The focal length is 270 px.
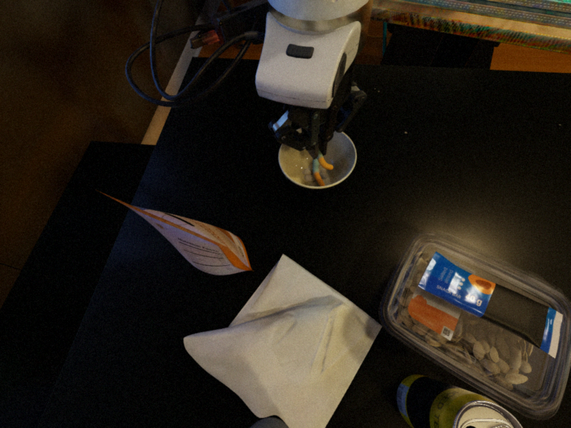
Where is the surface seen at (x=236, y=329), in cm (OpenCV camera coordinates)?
(-6.2, 14.7, 34.6)

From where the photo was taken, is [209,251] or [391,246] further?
[391,246]

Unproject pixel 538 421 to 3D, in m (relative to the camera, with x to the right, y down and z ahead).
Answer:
(0.291, 0.238, 0.314)

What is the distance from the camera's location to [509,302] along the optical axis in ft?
0.951

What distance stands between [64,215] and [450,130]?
3.309ft

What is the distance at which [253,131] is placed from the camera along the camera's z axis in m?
0.518

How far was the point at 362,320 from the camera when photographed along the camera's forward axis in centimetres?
36.3

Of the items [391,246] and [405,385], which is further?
[391,246]

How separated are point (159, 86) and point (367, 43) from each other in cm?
181.1

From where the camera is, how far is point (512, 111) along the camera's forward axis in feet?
1.616

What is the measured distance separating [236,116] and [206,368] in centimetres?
43.0

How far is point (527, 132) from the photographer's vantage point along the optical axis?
18.57 inches

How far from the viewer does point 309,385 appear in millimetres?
335

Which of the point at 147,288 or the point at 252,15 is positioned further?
the point at 147,288

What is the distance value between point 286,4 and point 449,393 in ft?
1.117

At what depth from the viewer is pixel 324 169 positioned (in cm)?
46.1

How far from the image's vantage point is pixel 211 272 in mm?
353

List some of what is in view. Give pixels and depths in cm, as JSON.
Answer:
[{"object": "dried mango bag", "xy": [226, 256], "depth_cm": 28.1}, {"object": "white napkin", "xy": [285, 325], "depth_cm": 34.6}, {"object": "blue snack packet", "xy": [532, 319], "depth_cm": 28.2}]
